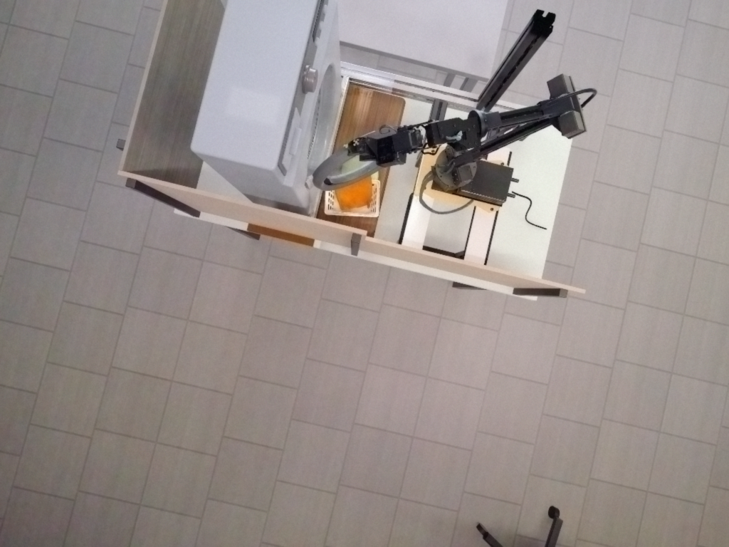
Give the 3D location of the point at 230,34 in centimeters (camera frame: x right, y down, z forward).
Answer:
(-22.2, -39.5, 65.9)

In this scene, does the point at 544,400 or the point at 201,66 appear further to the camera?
the point at 544,400

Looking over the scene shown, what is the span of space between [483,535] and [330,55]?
2127 mm

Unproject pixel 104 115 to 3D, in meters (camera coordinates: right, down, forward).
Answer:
(-1.297, -0.790, 1.986)

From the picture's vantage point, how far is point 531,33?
783 millimetres

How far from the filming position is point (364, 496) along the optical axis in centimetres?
196.4

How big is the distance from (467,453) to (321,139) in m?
1.683

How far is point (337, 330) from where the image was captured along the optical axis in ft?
6.520

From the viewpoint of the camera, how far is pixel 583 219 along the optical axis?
204.6cm

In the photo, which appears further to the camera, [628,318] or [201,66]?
[628,318]

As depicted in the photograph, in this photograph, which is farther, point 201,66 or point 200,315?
point 200,315

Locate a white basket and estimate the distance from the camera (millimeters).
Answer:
[354, 211], 1136 millimeters

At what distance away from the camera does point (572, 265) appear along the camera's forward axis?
2.037m

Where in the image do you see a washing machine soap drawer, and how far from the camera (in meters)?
[288, 149], 0.697 meters

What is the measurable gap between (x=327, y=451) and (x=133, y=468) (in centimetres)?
94.3

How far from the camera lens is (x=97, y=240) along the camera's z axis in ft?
6.444

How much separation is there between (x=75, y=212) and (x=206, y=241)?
0.655 meters

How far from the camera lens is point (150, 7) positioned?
2.011m

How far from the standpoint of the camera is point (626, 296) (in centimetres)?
204.0
